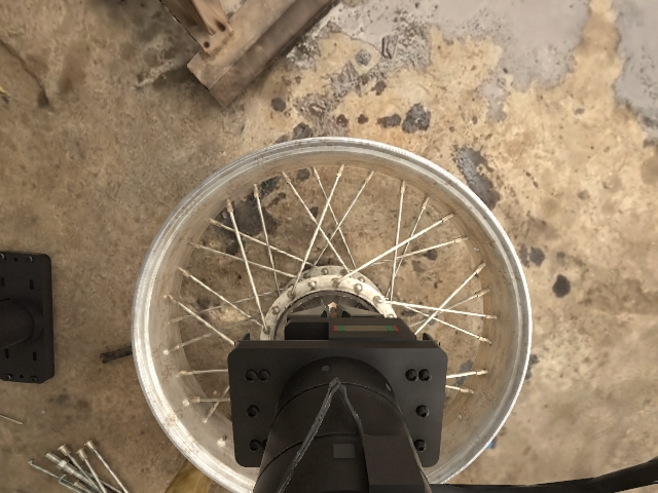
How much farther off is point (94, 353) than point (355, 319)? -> 7.6 inches.
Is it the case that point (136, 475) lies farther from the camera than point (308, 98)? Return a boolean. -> True
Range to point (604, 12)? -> 10.3 inches.
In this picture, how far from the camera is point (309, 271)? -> 9.6 inches.
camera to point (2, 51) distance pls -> 10.2 inches.
